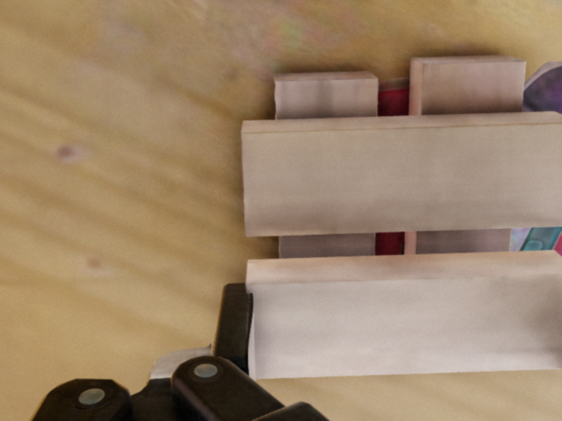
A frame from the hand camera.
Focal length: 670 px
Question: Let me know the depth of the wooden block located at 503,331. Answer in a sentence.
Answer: The camera is 0.155 metres from the wooden block located at 503,331.

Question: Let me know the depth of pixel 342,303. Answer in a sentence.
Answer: The camera is 0.152 metres from pixel 342,303.

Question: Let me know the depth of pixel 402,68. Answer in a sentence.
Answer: The camera is 0.173 metres from pixel 402,68.

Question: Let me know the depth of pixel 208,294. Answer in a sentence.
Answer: The camera is 0.192 metres from pixel 208,294.

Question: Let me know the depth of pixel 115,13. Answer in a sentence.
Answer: The camera is 0.168 metres from pixel 115,13.

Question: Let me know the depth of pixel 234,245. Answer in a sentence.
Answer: The camera is 0.188 metres from pixel 234,245.

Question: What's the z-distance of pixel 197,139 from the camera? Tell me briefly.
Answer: 0.178 metres, roughly.

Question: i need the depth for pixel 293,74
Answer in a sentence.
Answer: The depth is 0.169 metres.

